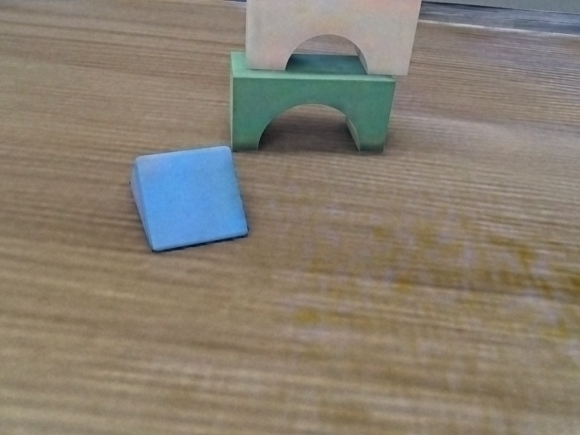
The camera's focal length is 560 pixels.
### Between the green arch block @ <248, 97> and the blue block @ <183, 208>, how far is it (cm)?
5.9 centimeters

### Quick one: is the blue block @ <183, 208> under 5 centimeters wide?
yes

